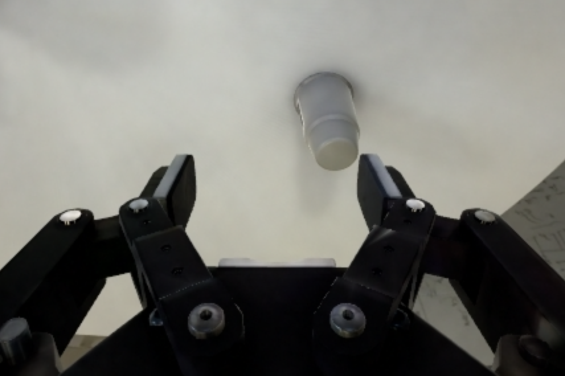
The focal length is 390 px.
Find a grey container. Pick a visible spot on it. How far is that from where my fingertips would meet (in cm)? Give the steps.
Where the fingertips would meet: pixel (276, 166), depth ≈ 17.3 cm
Grey container: pixel (318, 110), depth ≈ 26.6 cm
Forward = object depth - fingertip depth = 26.6 - 17.3 = 9.3 cm
Right of the fingertips ≈ 2.9 cm
Down from the fingertips ≈ -3.1 cm
Distance = sqrt(forward^2 + right^2 + down^2) = sqrt(9.3^2 + 2.9^2 + (-3.1)^2) = 10.2 cm
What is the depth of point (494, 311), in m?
0.100
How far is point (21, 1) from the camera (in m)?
0.257
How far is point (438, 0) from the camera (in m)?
0.265
